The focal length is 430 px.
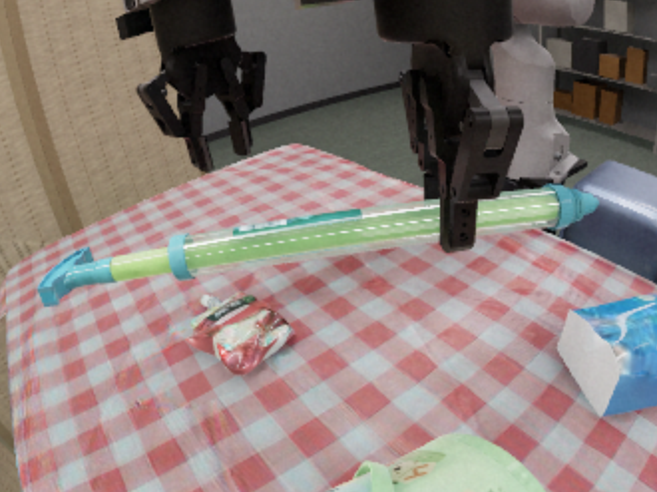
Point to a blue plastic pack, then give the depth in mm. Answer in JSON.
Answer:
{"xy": [654, 353], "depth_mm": 291}

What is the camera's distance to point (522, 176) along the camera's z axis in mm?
711

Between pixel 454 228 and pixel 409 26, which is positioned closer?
pixel 409 26

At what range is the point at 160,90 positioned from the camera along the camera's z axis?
0.333m

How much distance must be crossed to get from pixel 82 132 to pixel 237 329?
0.818 meters

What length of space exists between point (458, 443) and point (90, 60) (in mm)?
1118

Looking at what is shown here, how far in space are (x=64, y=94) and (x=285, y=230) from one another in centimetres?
92.6

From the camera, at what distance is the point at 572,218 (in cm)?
25.9

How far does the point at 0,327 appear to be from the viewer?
809 millimetres

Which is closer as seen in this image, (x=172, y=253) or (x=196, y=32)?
(x=172, y=253)

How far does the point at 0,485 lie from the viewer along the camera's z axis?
65.2cm

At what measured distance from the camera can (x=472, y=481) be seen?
6.68 inches

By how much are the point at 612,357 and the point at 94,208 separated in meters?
1.115

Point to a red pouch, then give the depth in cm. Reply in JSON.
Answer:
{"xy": [243, 321], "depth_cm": 42.1}

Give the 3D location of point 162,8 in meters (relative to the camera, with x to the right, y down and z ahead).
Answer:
(-0.138, -0.205, 0.306)

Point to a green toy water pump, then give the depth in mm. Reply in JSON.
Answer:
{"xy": [202, 261], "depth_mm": 252}

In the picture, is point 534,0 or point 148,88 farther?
point 534,0

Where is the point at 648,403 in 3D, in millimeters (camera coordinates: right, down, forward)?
(297, 136, 295)

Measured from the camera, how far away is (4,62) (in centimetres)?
69.0

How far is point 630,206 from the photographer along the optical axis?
1.883 ft
